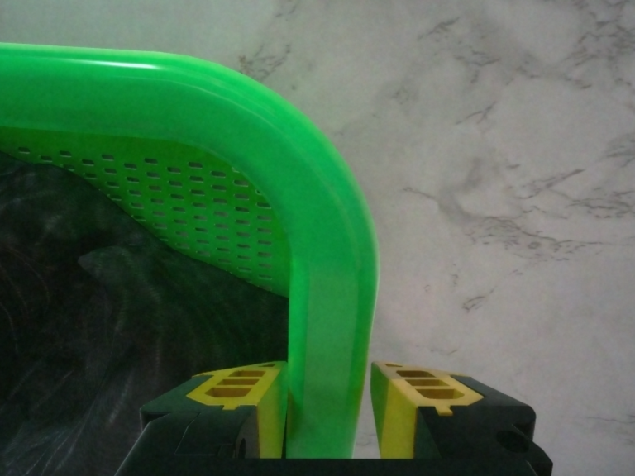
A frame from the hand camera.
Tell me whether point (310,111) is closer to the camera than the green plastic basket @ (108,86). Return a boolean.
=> False
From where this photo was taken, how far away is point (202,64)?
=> 8.2 centimeters
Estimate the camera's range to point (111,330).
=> 16.6 centimeters
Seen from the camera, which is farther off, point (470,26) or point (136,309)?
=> Point (470,26)
